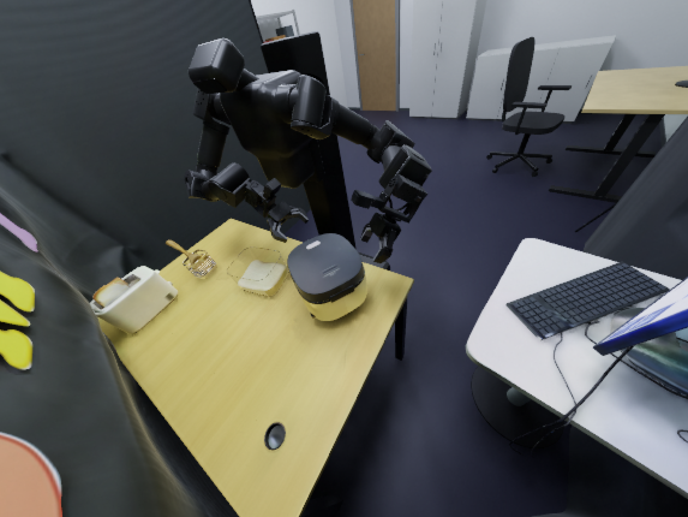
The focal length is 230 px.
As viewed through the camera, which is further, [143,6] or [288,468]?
[143,6]

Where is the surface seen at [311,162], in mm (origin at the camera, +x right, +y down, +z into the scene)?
(-134, -404, 937)

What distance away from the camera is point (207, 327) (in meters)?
0.889

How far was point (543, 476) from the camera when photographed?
0.980 meters

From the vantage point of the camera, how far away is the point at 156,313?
3.147 feet

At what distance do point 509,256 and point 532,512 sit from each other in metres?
1.439

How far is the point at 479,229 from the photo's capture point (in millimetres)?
2026

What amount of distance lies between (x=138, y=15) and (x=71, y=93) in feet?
1.749

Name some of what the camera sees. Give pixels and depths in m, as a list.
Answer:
- computer screen (676, 314): 0.361 m
- clear plastic container (269, 280): 0.883 m
- rice cooker (328, 274): 0.705 m
- white toaster (151, 292): 0.925 m
- bread slices (105, 297): 0.834 m
- black keyboard (546, 316): 0.676 m

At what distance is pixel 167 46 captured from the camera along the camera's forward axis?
4.094ft

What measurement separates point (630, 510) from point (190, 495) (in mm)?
1239

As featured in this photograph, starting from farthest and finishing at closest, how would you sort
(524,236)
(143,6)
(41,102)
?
1. (524,236)
2. (143,6)
3. (41,102)

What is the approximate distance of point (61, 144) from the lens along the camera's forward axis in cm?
106.8

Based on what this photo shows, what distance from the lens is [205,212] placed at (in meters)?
1.696

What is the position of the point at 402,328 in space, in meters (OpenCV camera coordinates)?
(0.283, 0.332, 1.083)

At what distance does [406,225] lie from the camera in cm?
222.4

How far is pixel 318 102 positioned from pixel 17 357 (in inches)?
35.20

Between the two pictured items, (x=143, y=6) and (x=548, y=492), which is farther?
(x=143, y=6)
